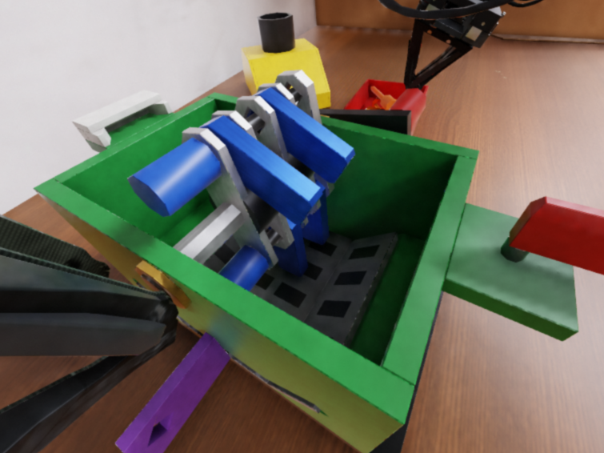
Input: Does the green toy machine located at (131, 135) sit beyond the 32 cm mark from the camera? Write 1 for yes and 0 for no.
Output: 0
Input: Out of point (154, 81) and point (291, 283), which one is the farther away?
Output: point (154, 81)
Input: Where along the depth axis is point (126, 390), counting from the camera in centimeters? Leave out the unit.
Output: 17.9
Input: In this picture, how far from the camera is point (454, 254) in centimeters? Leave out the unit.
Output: 8.4
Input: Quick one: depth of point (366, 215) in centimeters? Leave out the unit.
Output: 17.7
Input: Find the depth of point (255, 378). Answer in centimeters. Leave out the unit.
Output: 17.5
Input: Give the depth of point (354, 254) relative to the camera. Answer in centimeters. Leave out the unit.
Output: 18.2
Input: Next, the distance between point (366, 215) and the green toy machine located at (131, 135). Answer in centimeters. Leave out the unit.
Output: 14.6
